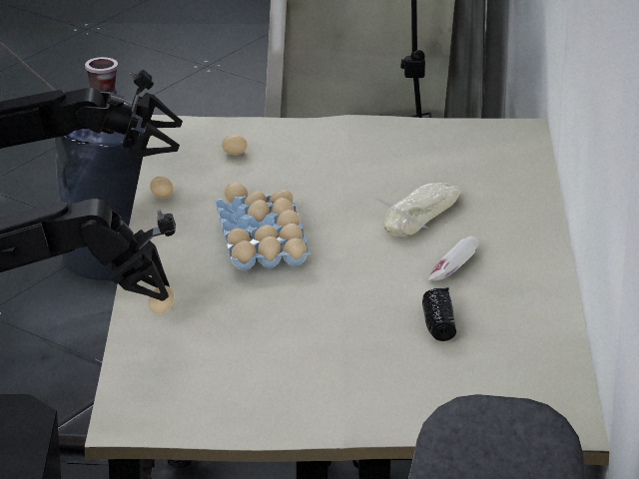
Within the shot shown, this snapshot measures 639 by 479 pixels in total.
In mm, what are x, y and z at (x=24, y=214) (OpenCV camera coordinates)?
(-490, -42, 3776)

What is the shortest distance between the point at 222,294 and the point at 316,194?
42.3 cm

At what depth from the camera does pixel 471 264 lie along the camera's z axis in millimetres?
4093

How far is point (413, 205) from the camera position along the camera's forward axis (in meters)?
4.218

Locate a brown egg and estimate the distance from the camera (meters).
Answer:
[157,306], 3.846 meters

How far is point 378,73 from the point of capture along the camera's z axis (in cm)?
524.9

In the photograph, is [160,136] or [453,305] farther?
[160,136]

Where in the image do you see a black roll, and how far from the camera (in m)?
(435, 310), 3.875 m

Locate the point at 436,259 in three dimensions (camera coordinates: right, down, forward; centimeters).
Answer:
(21.2, 3.7, 410.9)

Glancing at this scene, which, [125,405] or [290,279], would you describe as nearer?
[125,405]

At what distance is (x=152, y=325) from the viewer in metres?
3.898

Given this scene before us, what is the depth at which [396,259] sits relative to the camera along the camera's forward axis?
13.479ft

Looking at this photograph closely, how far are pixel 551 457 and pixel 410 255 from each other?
42.62 inches

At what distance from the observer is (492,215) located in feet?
13.989

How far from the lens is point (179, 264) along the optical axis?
4.089m

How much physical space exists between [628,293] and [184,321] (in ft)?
2.923

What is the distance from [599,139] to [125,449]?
92.4cm

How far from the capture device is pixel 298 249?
4054mm

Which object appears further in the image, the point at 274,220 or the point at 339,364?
the point at 274,220
